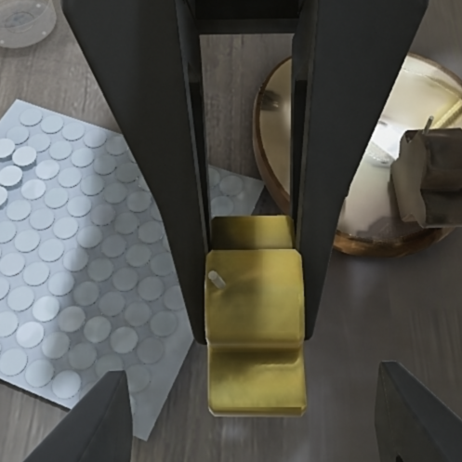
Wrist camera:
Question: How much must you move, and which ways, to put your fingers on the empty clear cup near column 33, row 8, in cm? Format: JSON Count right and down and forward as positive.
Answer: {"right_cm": -10.6, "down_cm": -1.0, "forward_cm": 26.0}

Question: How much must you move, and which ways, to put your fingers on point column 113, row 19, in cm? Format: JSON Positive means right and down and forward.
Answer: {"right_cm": -2.3, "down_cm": -5.7, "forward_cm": 3.1}

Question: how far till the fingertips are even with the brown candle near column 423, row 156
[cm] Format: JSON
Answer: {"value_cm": 12.0}

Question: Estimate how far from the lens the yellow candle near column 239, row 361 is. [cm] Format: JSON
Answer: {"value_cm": 12.6}

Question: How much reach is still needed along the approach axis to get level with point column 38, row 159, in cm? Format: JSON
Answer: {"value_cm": 18.0}

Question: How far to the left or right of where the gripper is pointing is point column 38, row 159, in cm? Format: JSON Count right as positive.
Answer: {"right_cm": -9.0}

